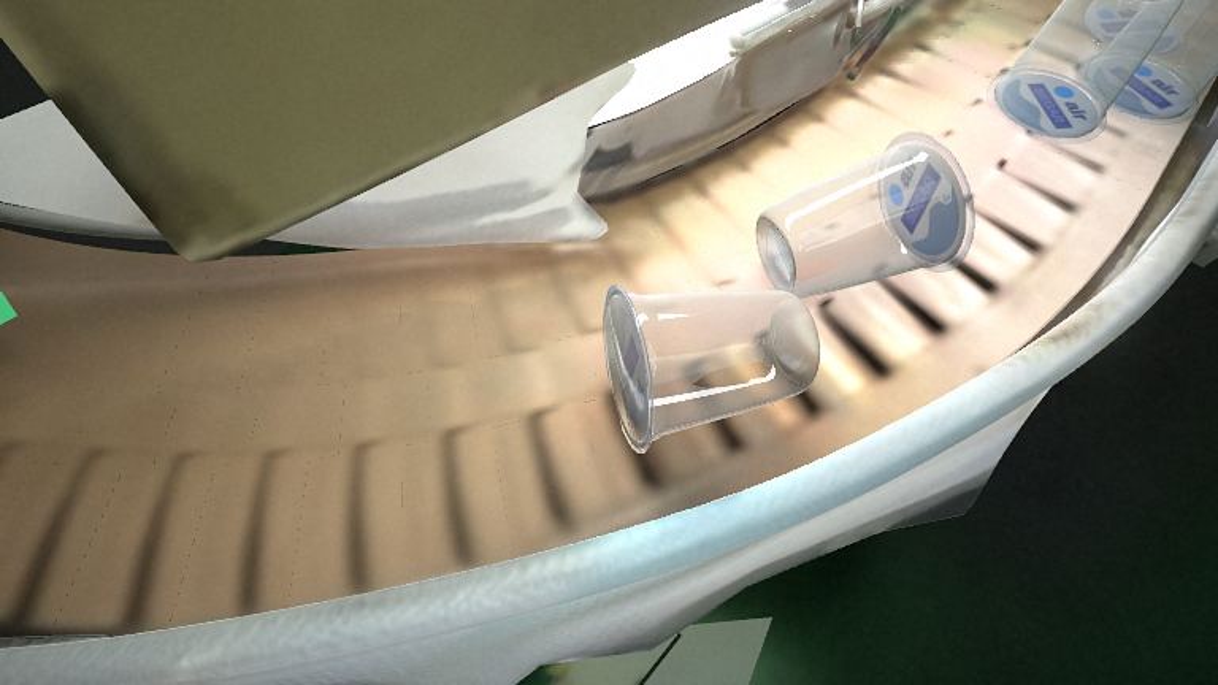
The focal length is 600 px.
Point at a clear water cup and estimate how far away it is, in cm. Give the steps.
Position in the image: (923, 203)
Opposite edges: (837, 172), (894, 275)
Size in the image = sqrt((894 - 837)^2 + (275 - 172)^2) = 118 px
True size ≈ 5.9 cm
Depth = focal length * true size / size in the image = 600 * 5.9 / 118 = 30.0 cm
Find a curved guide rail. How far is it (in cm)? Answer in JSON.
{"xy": [520, 592], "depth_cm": 19.5}
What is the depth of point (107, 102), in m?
0.113
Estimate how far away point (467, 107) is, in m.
0.151
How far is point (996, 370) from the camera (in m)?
0.242
